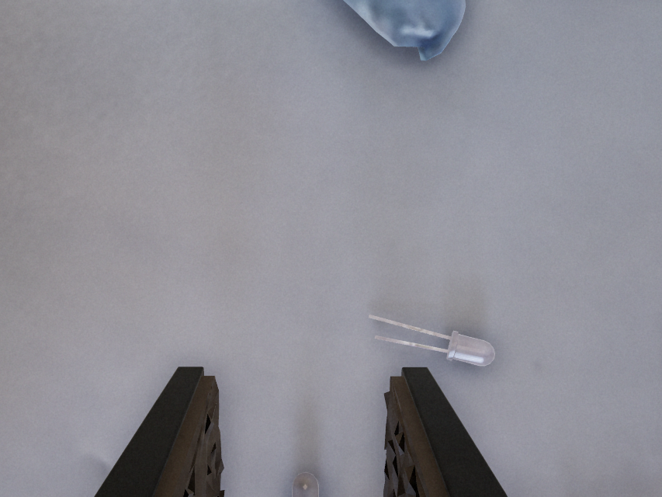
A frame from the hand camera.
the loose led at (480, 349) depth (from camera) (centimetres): 11.3
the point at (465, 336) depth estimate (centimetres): 11.6
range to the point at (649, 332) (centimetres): 12.2
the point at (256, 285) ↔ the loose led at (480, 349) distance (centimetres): 4.6
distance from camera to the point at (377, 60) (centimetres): 13.1
